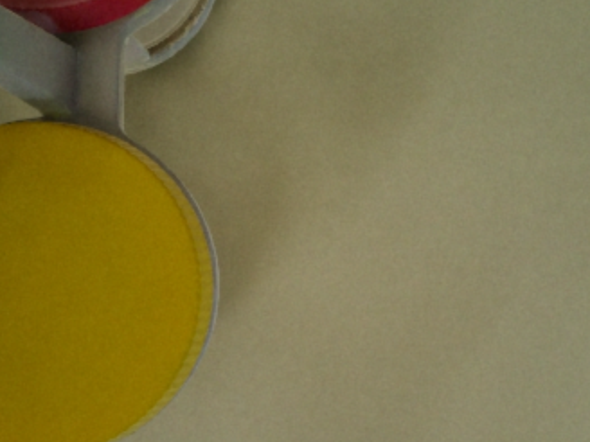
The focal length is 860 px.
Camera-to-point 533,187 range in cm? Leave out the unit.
31.9
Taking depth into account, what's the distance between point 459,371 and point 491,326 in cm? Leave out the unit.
2.1
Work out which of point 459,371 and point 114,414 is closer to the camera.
point 114,414
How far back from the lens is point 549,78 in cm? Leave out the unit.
32.2
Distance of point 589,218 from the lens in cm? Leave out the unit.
31.8
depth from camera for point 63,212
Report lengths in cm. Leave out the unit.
22.7
